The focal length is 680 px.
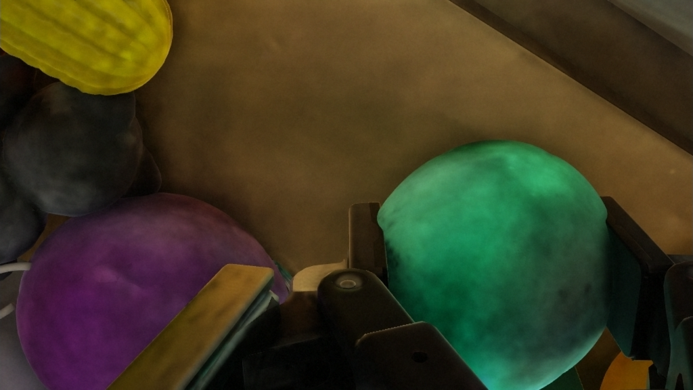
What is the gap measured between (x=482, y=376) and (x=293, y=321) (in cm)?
4.3

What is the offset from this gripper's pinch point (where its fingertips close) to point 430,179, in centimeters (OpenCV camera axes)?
(-1.4, -1.1, -2.3)

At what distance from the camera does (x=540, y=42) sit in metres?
0.178

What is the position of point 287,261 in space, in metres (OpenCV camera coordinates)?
(-0.018, 0.020, 0.207)

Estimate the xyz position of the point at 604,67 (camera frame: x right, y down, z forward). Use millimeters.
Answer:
(69, -34, 181)

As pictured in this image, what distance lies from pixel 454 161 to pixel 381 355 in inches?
2.54

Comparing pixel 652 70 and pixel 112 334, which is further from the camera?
pixel 652 70

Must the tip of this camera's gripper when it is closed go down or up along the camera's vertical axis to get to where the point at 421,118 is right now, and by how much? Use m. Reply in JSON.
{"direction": "up", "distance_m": 0.028}

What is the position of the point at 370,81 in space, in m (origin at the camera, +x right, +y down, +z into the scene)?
(0.006, -0.029, 0.175)

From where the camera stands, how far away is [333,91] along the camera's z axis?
178mm

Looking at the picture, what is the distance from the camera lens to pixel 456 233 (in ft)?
0.440

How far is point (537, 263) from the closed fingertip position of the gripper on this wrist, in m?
0.037

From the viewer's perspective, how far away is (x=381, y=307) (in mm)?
111

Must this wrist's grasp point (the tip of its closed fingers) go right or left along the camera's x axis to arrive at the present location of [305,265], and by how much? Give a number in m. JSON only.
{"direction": "left", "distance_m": 0.045}

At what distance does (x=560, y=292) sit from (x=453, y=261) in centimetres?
2.2

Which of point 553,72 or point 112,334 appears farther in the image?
point 553,72

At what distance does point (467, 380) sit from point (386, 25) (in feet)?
0.340

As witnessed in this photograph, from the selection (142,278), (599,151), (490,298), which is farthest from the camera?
(599,151)

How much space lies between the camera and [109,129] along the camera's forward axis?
0.517 ft

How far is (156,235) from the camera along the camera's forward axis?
0.159 metres

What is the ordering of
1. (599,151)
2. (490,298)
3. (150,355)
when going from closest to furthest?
(150,355), (490,298), (599,151)

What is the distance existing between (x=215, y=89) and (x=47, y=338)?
74mm

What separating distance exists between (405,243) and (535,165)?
0.033 meters

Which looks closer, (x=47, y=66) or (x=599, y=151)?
(x=47, y=66)

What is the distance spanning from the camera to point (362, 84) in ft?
0.577

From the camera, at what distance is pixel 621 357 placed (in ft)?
0.658

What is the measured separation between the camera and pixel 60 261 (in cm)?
15.6
